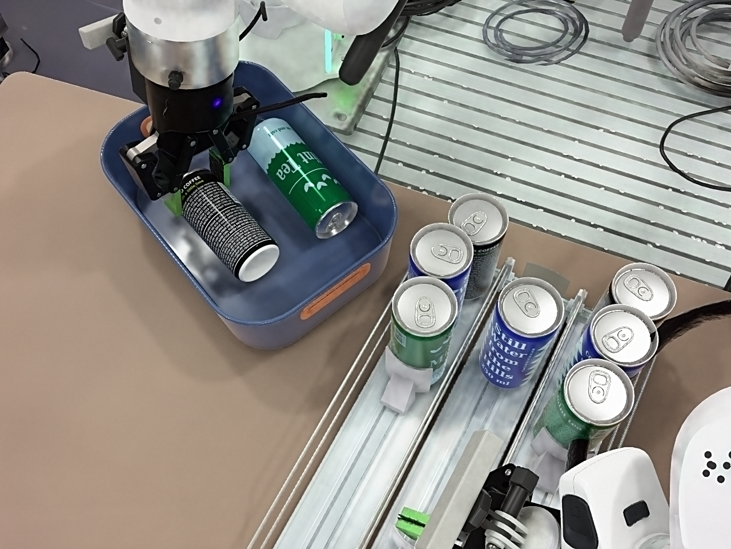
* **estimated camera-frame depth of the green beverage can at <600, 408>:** 56 cm
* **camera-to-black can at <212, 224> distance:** 73 cm
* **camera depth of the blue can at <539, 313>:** 60 cm
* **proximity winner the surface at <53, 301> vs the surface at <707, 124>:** the surface at <53, 301>
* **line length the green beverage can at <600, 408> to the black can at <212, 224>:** 39 cm
